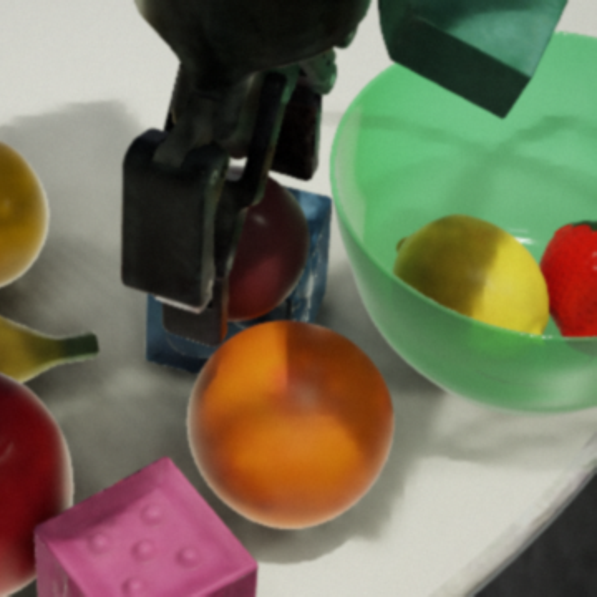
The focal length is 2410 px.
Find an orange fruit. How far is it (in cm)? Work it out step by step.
Position in the image: (272, 398)
Edges: (217, 349), (362, 495)
Size in the image = √((362 - 217)² + (495 - 349)²) = 206 px
True size ≈ 7.0 cm
Depth = focal length · true size / size in the image = 2410 · 7.0 / 206 = 81.9 cm
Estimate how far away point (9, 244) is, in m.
0.894
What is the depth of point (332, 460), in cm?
80.3
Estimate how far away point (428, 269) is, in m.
0.866
